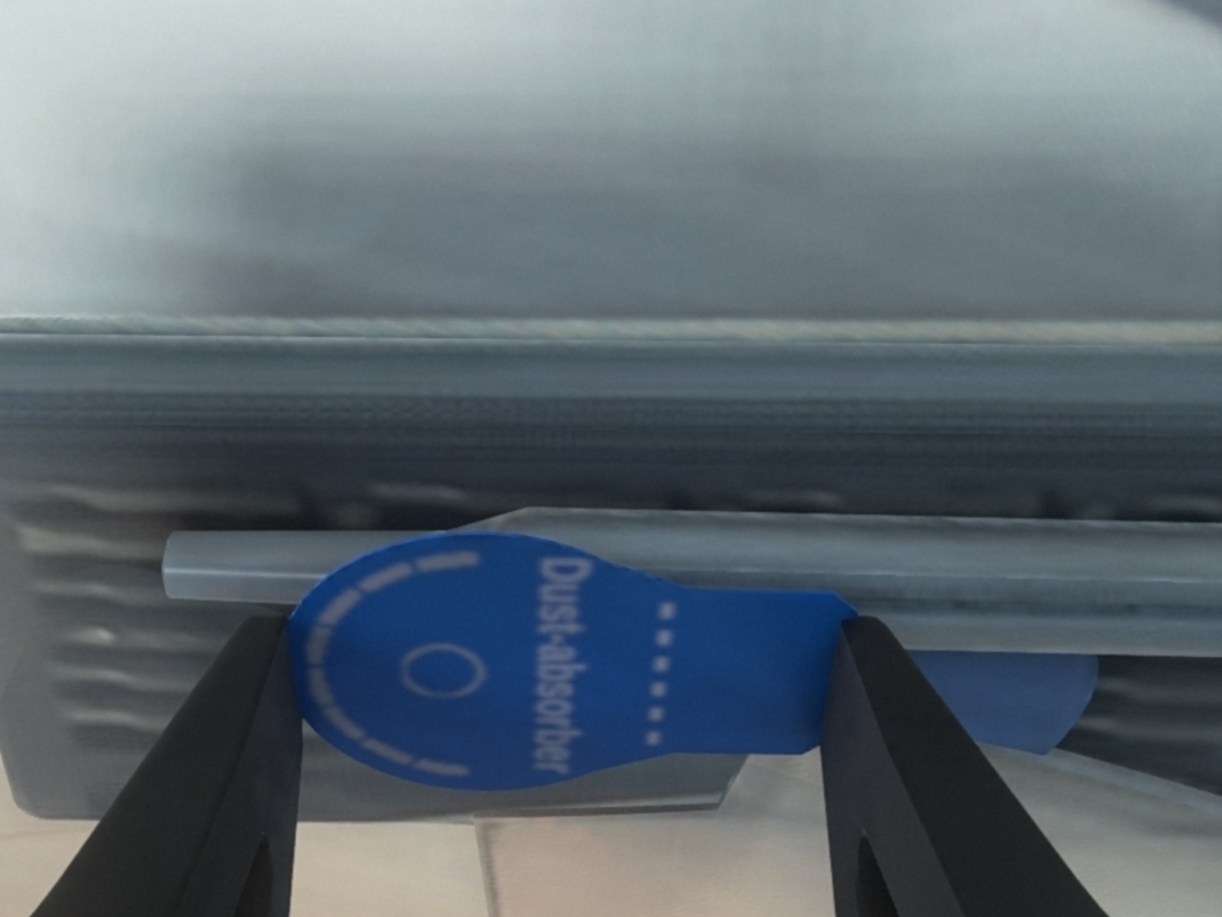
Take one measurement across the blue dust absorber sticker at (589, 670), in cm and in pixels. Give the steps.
Actual size ≈ 4.0 cm
Endpoints: (289, 644), (827, 691)
Size in pixels = √((827 − 289)² + (691 − 644)²) = 540 px
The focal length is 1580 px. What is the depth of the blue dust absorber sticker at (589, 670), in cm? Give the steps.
Depth = focal length × actual size / size in pixels = 1580 × 4.0 / 540 = 11.7 cm
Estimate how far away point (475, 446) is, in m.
0.14
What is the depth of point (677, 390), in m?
0.15
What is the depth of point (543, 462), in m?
0.14
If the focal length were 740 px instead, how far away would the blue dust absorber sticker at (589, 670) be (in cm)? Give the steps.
Depth = focal length × actual size / size in pixels = 740 × 4.0 / 540 = 5.5 cm
